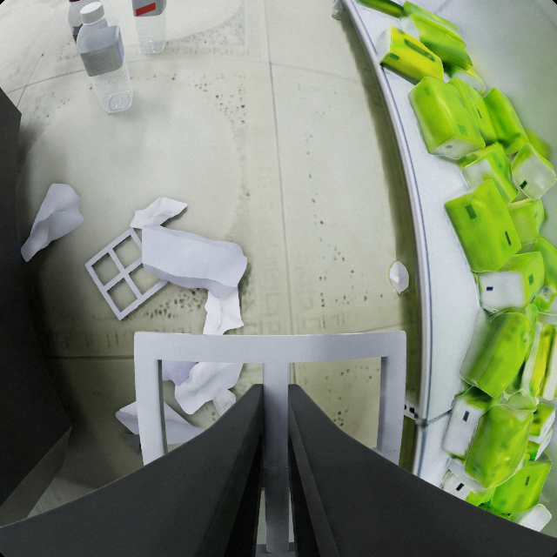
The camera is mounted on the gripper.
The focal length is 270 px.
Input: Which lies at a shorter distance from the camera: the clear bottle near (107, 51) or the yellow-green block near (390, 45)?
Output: the clear bottle
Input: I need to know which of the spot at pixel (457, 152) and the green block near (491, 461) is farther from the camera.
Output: the spot at pixel (457, 152)
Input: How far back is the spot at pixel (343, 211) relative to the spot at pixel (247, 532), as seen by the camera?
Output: 37.0 centimetres
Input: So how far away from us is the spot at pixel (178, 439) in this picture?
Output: 31.9 centimetres
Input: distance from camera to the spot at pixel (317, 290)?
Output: 39.0 centimetres
